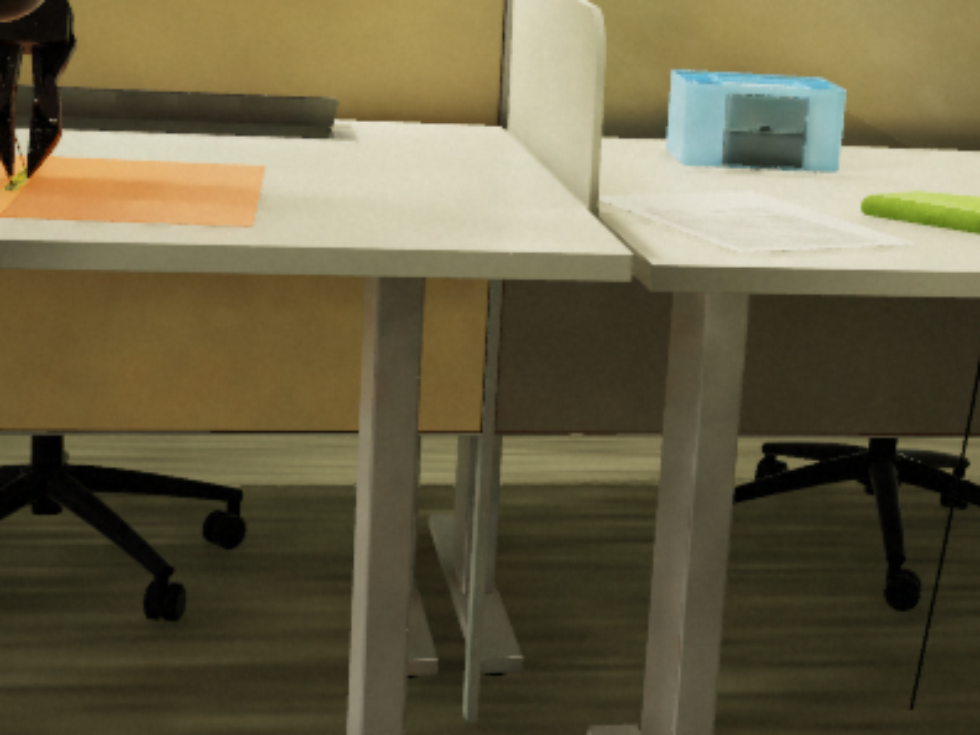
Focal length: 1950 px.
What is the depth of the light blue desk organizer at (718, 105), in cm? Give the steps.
Actual size ~ 21.8 cm
Opposite edges: (668, 117), (843, 126)
Apparent size = sqrt((843 - 668)**2 + (126 - 117)**2) = 175 px
Depth = focal length * actual size / apparent size = 1950 * 21.8 / 175 = 242.9 cm
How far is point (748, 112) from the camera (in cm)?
234.2
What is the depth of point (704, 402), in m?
2.145
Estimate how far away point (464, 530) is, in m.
3.057
